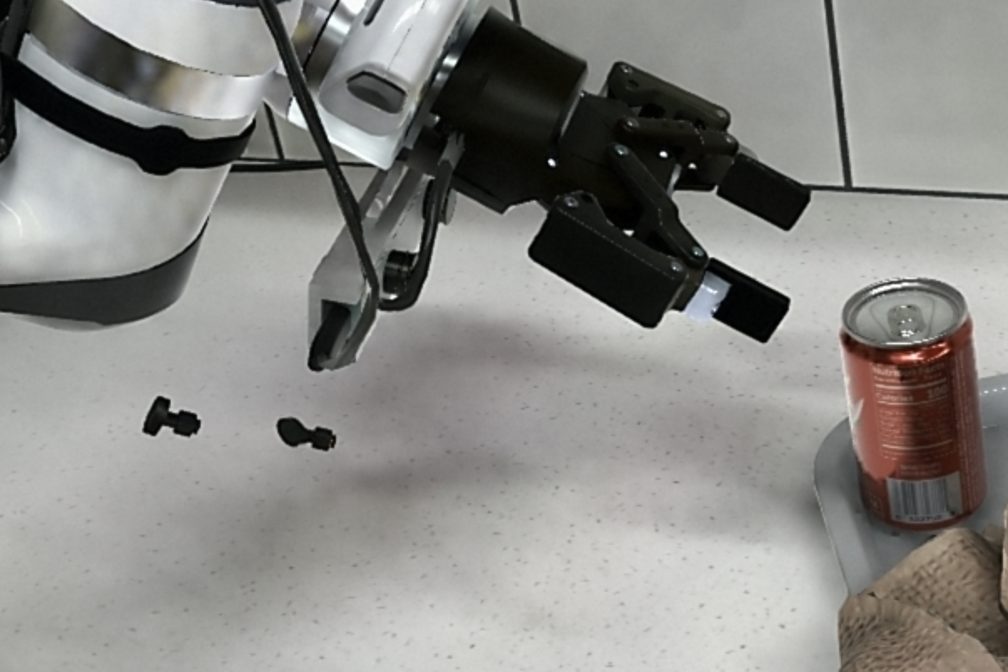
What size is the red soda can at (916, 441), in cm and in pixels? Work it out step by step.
Actual span ≈ 11.3 cm
Endpoints: (901, 277), (926, 534)
Apparent span = √((926 - 901)² + (534 - 277)²) = 258 px
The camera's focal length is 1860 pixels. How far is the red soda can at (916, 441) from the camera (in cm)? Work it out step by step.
Depth = focal length · actual span / apparent span = 1860 · 11.3 / 258 = 81.5 cm
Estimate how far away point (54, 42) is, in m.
0.648
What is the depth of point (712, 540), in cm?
85.3
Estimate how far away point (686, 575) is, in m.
0.835
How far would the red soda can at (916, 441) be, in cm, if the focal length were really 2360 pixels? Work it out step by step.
Depth = focal length · actual span / apparent span = 2360 · 11.3 / 258 = 103.4 cm
